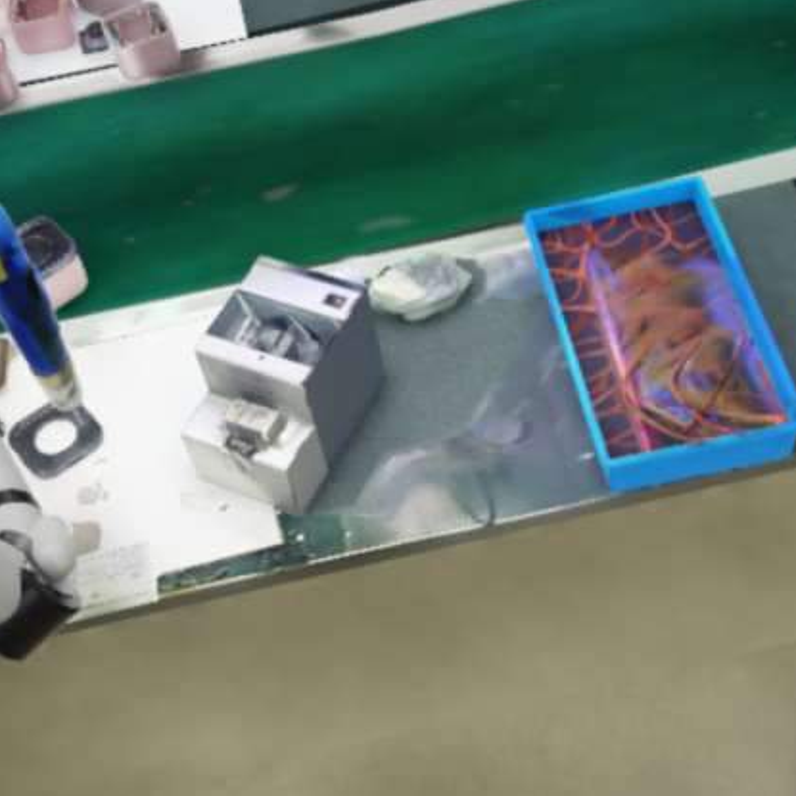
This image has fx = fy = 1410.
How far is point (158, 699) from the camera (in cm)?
214.9
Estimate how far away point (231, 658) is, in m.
2.173
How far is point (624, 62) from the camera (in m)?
1.767
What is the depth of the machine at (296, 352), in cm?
143.3
